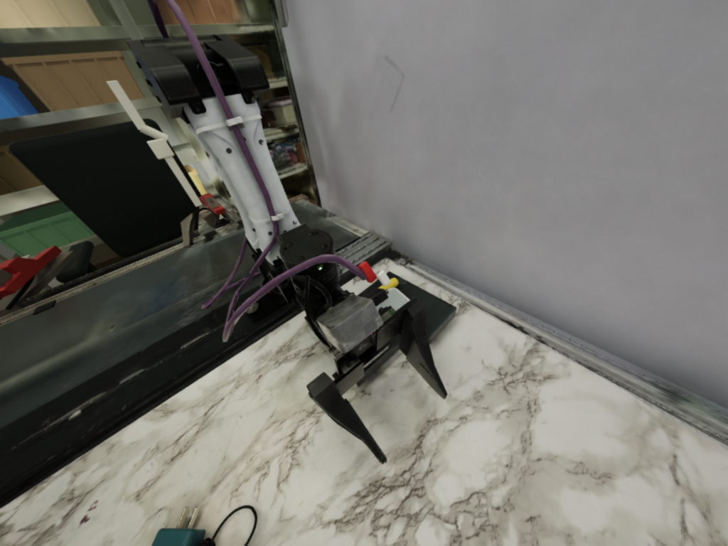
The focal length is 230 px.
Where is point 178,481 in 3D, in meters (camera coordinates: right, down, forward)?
(-0.232, 0.261, 0.281)

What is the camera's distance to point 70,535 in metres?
0.257

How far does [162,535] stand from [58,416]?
328 millimetres

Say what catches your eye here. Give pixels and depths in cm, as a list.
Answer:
- small teal plug [183,537]: 22.4 cm

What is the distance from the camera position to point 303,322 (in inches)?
17.63

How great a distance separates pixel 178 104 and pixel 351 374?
303mm

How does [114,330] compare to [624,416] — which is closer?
[624,416]

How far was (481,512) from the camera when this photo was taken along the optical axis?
228 millimetres

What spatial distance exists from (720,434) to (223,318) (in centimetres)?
77.0

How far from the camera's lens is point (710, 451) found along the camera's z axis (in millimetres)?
238

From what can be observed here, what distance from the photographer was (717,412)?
275mm

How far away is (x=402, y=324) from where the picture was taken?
0.262 metres

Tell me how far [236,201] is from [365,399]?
1.133ft

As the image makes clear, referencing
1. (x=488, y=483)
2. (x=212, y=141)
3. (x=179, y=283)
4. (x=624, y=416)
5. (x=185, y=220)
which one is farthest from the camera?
(x=185, y=220)

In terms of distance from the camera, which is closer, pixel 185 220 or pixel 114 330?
pixel 114 330

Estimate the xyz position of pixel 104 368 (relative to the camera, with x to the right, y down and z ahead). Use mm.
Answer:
(-495, 182, 428)

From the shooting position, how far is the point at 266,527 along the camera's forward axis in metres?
0.240

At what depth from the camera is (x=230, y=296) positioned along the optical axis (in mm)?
538
